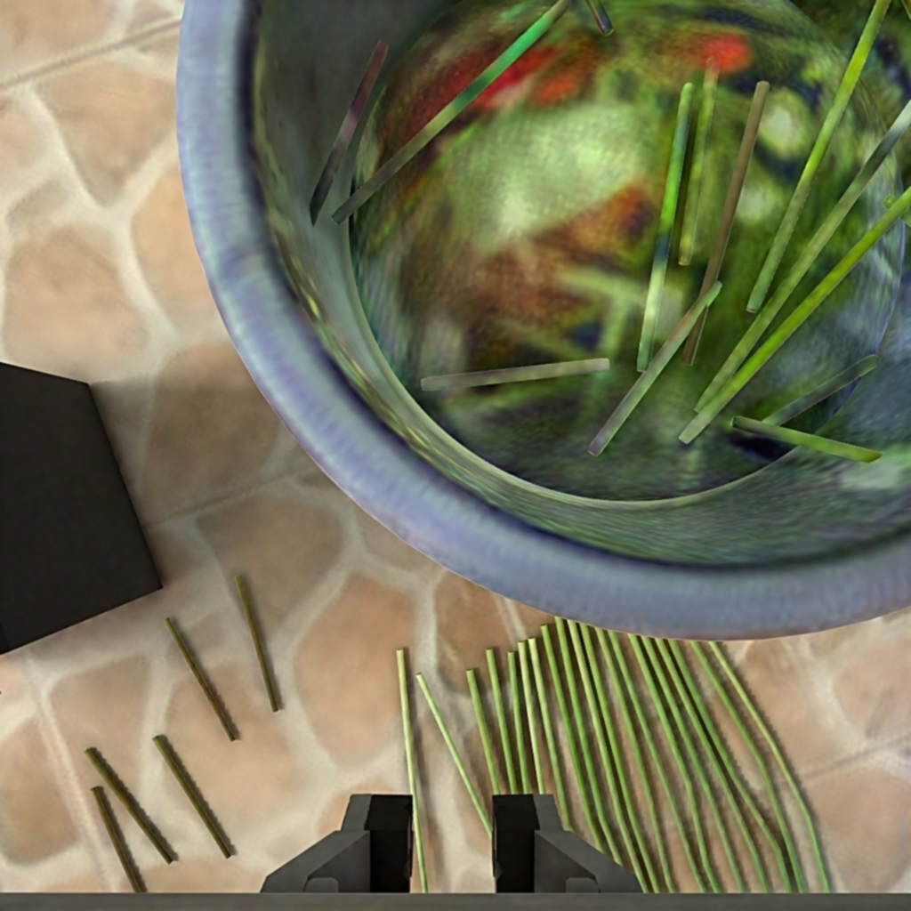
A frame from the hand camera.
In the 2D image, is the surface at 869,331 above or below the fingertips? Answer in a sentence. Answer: The surface at 869,331 appears above the fingertips in the 2D image.
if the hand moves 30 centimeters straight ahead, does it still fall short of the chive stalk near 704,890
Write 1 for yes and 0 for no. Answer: 0
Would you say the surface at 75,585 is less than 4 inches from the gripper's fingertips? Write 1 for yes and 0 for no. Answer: 0
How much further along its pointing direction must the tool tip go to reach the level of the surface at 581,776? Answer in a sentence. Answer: The forward offset of the surface at 581,776 from the gripper's fingertips along the tool axis is 256 millimeters.
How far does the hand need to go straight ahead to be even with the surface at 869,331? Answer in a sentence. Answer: To be level with the surface at 869,331, the gripper must still advance 71 millimeters.
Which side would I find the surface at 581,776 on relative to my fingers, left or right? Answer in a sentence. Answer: Horizontally, the surface at 581,776 is offset from the gripper to the right.
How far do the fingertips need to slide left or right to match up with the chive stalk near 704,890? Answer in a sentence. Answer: To be in line with the chive stalk near 704,890, the fingertips should slide 158 millimeters right.
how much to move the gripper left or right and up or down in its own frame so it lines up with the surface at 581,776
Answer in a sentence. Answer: In the gripper's own frame, pointing the fingers straight at the surface at 581,776 calls for a shift of 81 millimeters right and 123 millimeters down.
